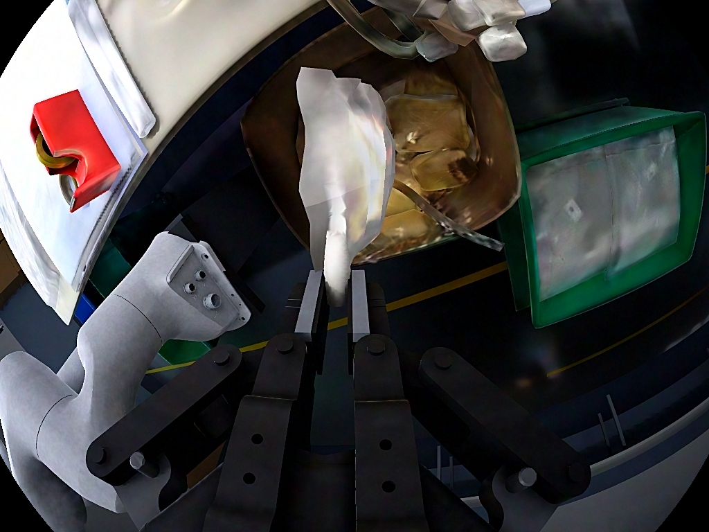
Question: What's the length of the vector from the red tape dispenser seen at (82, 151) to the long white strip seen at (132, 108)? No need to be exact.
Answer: About 5 inches.

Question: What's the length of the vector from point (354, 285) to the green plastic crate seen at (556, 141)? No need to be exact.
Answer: About 31 inches.

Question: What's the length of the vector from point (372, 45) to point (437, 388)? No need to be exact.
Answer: About 25 inches.

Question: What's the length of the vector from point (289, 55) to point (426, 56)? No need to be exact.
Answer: About 35 inches.

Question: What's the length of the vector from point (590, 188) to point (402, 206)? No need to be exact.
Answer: About 23 inches.

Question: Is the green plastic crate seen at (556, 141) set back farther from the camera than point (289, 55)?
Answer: No

